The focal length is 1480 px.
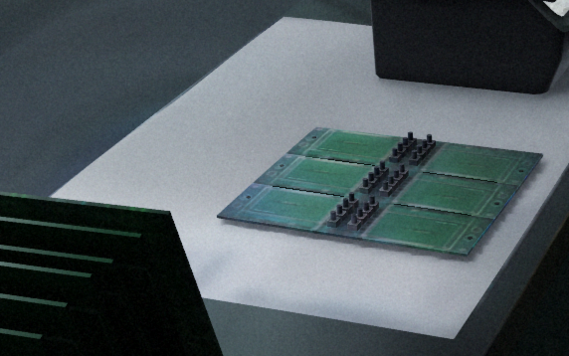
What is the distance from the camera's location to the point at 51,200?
0.501 m

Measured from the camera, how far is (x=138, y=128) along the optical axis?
1.012 m

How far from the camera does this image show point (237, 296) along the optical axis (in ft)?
2.596

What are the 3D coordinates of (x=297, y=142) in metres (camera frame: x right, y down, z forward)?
(0.009, -0.023, 0.970)

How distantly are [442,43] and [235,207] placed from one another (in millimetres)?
229

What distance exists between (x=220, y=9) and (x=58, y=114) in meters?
0.236

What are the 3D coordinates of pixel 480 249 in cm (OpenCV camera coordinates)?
(10.9, 4.0, 81.7)

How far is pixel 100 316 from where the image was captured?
456mm

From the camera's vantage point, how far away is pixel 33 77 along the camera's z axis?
113.9cm

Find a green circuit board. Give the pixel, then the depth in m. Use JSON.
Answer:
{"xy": [456, 190], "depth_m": 0.876}

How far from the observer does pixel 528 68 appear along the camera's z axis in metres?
1.002

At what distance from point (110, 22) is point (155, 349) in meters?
0.760

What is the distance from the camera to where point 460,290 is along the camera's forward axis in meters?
0.777

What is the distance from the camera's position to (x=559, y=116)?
974 millimetres
